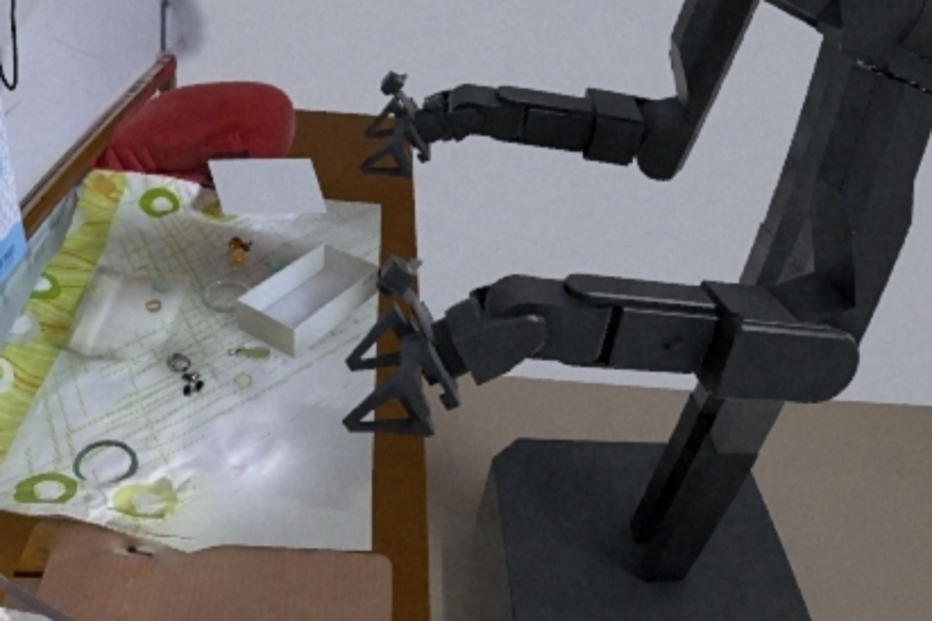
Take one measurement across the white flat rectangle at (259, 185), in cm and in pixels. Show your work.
Real size ≈ 17.2 cm
Edges: (215, 187), (319, 184)
Size in pixels = √((319 − 215)² + (187 − 184)²) = 104 px
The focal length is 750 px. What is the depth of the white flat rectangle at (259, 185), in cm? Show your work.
Depth = focal length × real size / size in pixels = 750 × 17.2 / 104 = 124.0 cm
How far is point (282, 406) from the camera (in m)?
0.876
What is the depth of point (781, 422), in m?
2.024
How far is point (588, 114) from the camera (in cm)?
107.4
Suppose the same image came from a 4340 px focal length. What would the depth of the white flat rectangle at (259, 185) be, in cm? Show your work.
Depth = focal length × real size / size in pixels = 4340 × 17.2 / 104 = 717.8 cm
